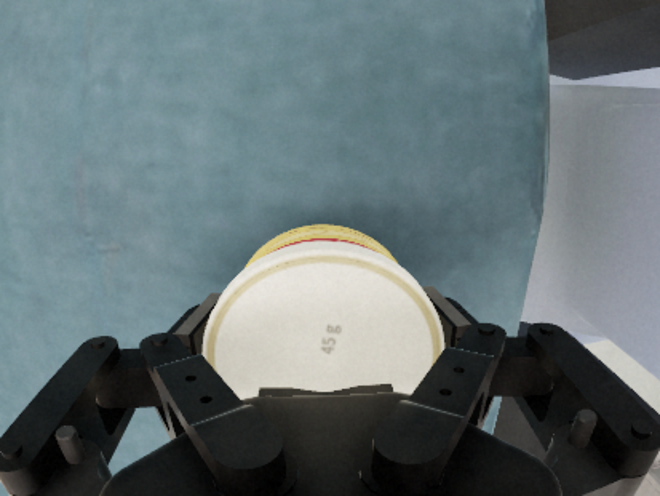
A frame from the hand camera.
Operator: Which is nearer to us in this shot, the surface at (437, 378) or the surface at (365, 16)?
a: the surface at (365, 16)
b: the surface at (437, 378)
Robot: b
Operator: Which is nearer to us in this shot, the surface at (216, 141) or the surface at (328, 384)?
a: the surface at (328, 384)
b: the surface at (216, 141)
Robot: a
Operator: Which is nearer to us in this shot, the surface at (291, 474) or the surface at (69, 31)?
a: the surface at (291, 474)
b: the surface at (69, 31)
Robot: a
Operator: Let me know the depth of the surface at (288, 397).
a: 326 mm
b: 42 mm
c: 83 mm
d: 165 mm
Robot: c
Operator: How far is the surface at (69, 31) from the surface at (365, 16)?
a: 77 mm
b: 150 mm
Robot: b
